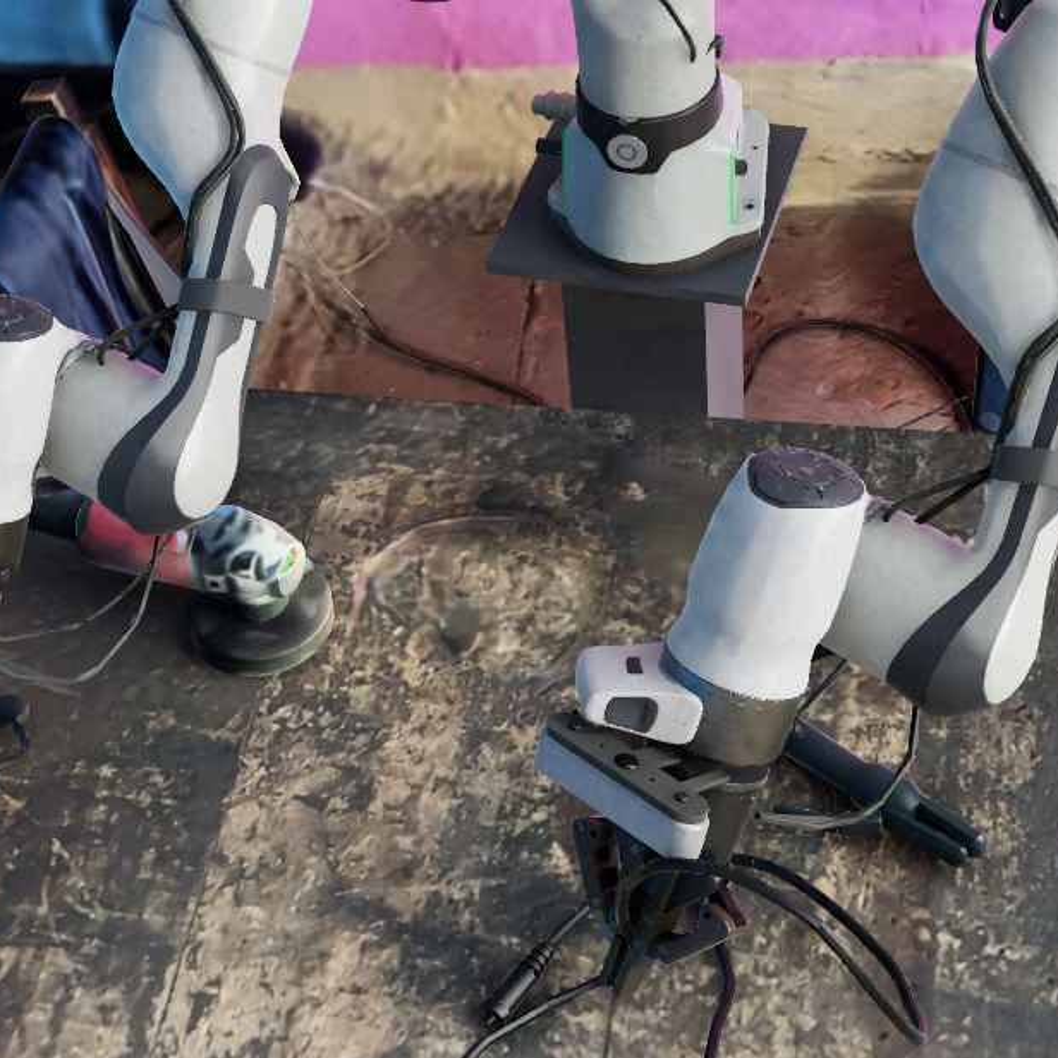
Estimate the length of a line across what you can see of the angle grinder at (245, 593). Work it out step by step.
True size ≈ 10.7 cm
Edge pixels: (189, 628), (305, 557)
Size in the image = √((305 - 189)² + (628 - 557)²) = 136 px
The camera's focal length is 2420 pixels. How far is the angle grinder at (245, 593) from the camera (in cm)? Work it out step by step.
Distance from the camera = focal length · true size / size in the image = 2420 · 10.7 / 136 = 190.4 cm
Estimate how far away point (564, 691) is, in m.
1.78
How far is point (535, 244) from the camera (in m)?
2.11
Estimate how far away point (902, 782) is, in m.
1.64
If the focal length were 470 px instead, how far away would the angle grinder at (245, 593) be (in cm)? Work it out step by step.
Distance from the camera = focal length · true size / size in the image = 470 · 10.7 / 136 = 37.0 cm
